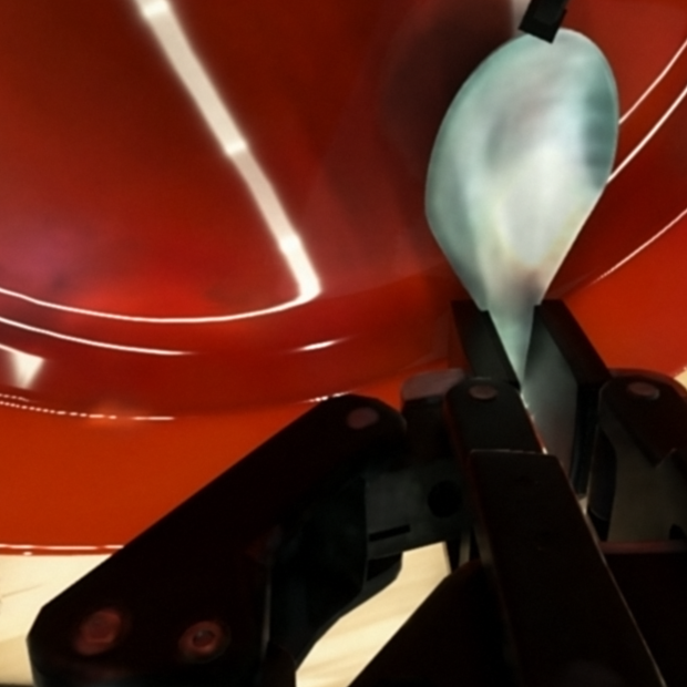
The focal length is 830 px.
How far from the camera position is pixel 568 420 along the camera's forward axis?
5.41 inches

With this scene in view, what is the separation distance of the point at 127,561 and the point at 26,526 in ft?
0.296

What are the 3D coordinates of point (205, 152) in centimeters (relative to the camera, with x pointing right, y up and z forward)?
(-2.3, 3.2, 13.6)

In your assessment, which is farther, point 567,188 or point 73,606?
point 567,188

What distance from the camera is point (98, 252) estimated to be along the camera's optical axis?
148 millimetres

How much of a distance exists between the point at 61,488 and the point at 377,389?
0.224ft

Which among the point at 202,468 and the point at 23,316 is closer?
the point at 23,316

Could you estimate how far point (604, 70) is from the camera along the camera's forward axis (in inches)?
5.12

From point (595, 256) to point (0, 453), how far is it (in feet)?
0.411

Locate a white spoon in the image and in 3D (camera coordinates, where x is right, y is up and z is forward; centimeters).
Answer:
[499, 167], at (2.8, 3.1, 14.5)

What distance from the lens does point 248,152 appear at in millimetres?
139

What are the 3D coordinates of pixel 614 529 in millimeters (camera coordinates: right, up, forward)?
(39, -27, 121)

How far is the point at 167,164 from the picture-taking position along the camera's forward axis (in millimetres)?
137

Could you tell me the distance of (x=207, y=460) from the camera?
0.588 ft

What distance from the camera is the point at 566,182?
148 millimetres

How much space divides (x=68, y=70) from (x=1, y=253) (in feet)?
0.128

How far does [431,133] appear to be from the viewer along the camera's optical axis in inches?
5.77

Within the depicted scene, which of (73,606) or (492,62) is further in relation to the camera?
(492,62)
